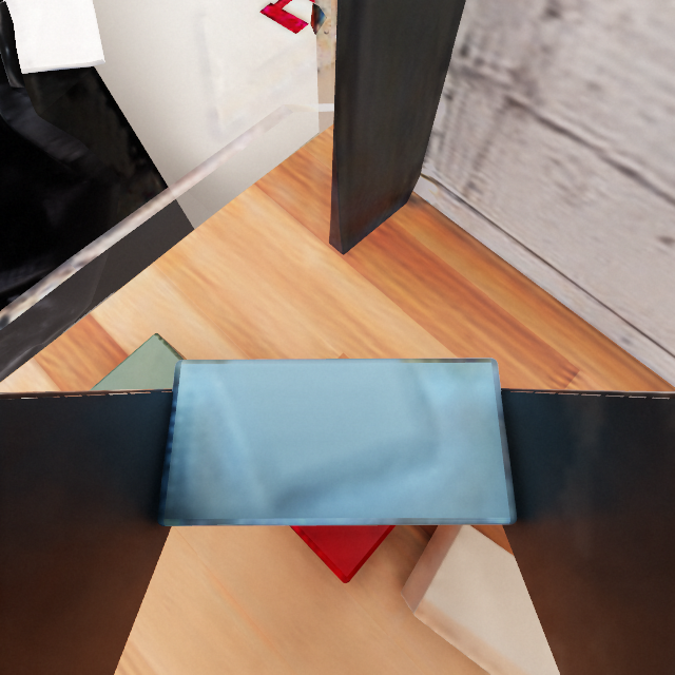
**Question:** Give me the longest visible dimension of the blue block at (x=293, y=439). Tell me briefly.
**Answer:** 0.059 meters, roughly.

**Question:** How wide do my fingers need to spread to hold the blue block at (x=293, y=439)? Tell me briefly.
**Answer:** I'd estimate 0.028 meters.

